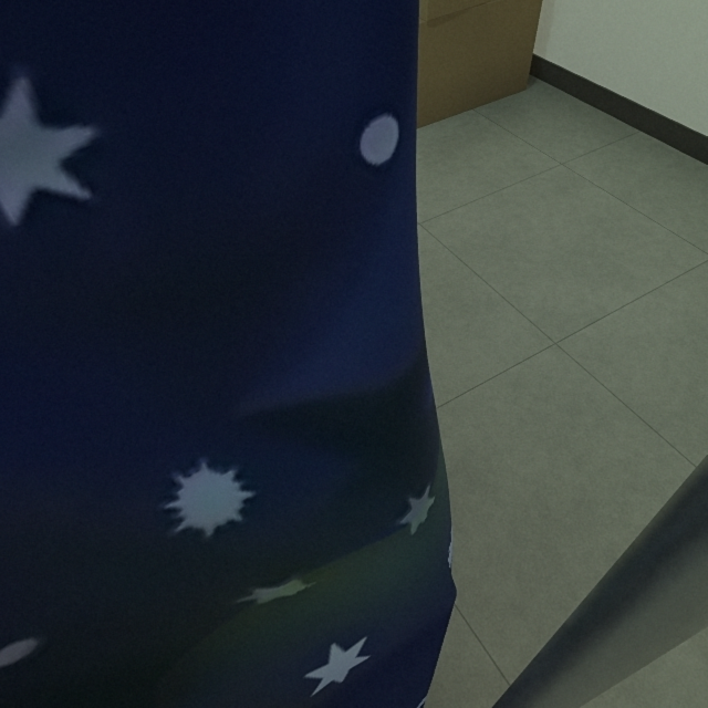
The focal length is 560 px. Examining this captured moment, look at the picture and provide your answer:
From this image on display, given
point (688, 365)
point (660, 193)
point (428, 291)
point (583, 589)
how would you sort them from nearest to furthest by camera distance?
1. point (583, 589)
2. point (688, 365)
3. point (428, 291)
4. point (660, 193)

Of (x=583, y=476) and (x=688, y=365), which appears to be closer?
(x=583, y=476)

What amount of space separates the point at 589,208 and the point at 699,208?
33.5 centimetres

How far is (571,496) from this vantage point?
3.778 ft

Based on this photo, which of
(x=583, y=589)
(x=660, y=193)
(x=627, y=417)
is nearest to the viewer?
(x=583, y=589)

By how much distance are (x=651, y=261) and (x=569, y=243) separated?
22.8 centimetres

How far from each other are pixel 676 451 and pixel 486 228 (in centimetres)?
84.9

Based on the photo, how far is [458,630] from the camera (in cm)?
99.8

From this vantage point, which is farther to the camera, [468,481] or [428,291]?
[428,291]

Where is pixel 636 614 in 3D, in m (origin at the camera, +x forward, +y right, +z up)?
(0.117, 0.059, -0.054)

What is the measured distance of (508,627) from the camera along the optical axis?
997 millimetres

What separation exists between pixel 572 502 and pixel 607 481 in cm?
9.6

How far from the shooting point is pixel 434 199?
1.84 meters

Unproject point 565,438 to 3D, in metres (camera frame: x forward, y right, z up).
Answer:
(1.239, 0.470, -0.188)

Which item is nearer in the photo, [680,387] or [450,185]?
[680,387]

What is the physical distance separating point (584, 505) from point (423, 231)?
3.109 feet

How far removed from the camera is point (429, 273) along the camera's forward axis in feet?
5.29

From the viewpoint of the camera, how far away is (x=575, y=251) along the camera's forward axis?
164.2 cm

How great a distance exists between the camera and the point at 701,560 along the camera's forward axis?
92mm

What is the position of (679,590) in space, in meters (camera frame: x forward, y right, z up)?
(0.101, 0.059, -0.043)

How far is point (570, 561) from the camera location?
1.07 metres

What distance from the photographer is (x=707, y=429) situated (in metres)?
1.24

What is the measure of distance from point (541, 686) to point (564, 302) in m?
1.44
